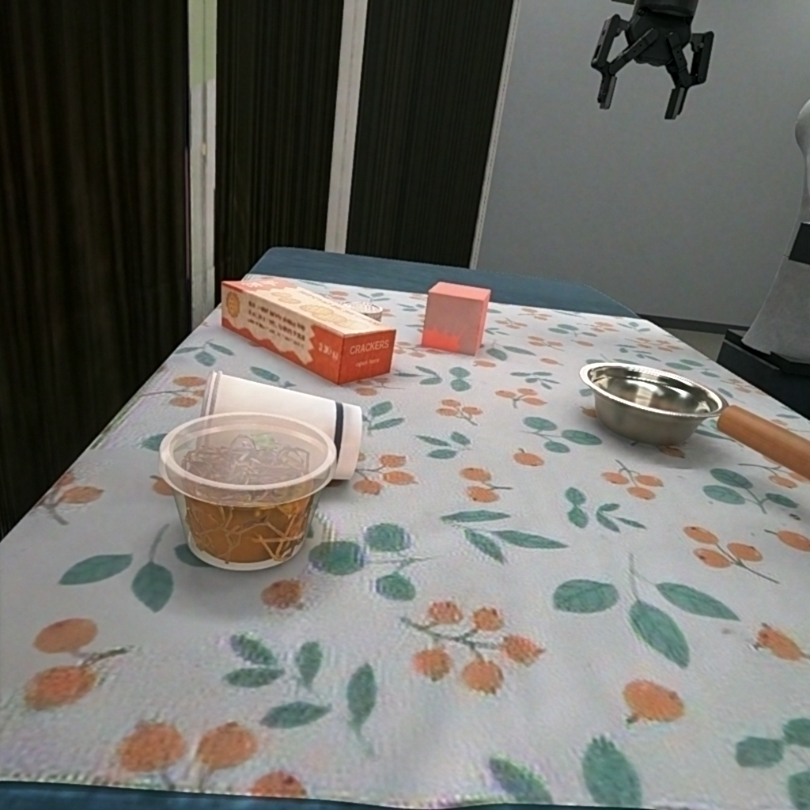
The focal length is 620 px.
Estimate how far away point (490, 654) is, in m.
0.302
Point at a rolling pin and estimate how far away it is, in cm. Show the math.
Position in the image: (785, 441)
Endpoints: (761, 454), (777, 424)
Size in pixels = √((777 - 761)² + (454 - 424)²) = 34 px
Physical size ≈ 2.6 cm
Distance = focal length · physical size / size in pixels = 620 · 2.6 / 34 = 47.4 cm
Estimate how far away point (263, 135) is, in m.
1.361
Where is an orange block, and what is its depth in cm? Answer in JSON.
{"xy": [459, 333], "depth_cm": 74.9}
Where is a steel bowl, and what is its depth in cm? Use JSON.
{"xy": [654, 411], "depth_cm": 52.5}
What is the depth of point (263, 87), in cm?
132.0
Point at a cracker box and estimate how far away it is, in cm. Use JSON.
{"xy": [249, 314], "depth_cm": 69.2}
